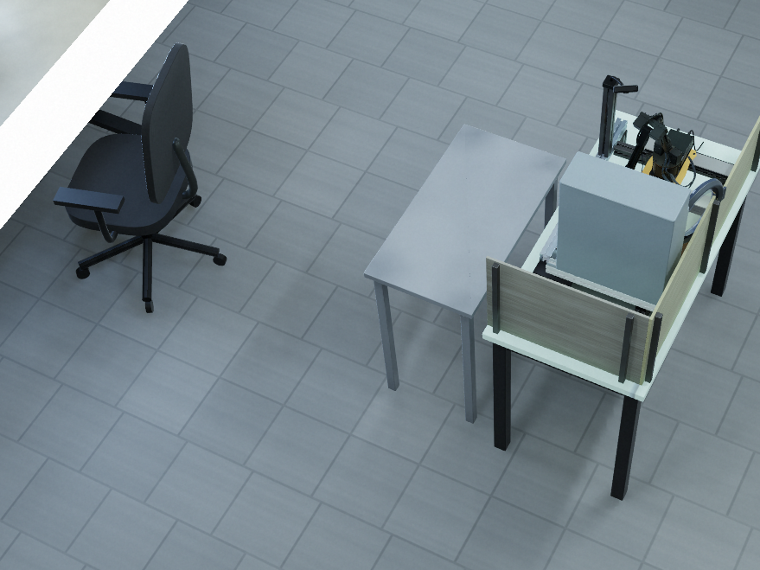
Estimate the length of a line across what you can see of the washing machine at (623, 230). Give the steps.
Physical span ≈ 41.9 cm
Opposite edges: (558, 208), (682, 250)
Apparent span = √((682 − 558)² + (250 − 208)²) = 131 px
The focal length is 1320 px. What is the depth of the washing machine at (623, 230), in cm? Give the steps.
Depth = focal length × physical span ÷ apparent span = 1320 × 41.9 ÷ 131 = 422.2 cm
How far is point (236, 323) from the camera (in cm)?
548.4
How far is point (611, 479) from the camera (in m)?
4.97
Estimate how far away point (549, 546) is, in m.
4.83
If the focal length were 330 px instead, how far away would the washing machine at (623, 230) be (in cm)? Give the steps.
Depth = focal length × physical span ÷ apparent span = 330 × 41.9 ÷ 131 = 105.5 cm
